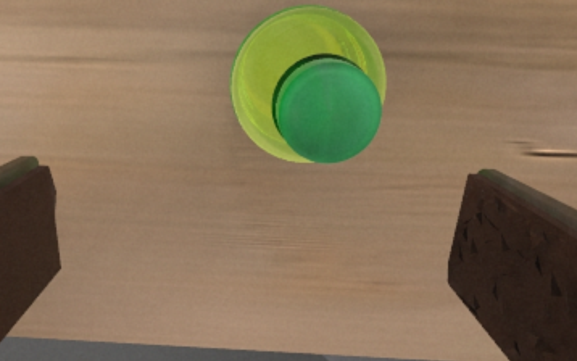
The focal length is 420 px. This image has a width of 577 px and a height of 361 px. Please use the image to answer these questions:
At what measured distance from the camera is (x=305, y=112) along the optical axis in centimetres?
11.8

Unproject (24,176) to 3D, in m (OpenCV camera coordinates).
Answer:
(-0.050, -0.001, 0.073)

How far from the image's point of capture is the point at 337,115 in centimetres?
11.9

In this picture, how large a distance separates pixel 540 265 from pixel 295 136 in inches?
2.68

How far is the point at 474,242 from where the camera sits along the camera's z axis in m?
0.09

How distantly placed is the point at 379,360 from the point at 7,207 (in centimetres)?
94.9

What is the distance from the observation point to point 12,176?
7.1cm

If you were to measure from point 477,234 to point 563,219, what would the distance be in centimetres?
1.9

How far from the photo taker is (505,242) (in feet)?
0.25

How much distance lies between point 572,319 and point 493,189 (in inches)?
1.00

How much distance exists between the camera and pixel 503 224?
0.08 metres

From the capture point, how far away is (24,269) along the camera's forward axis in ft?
0.24

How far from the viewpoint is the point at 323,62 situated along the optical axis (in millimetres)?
118

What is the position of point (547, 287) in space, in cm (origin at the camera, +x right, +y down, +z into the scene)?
(3.7, 1.5, 6.6)

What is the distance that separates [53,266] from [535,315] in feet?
0.29

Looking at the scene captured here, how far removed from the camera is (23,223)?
7.1 centimetres

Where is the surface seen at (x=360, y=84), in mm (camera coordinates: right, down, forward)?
(19, -27, 117)
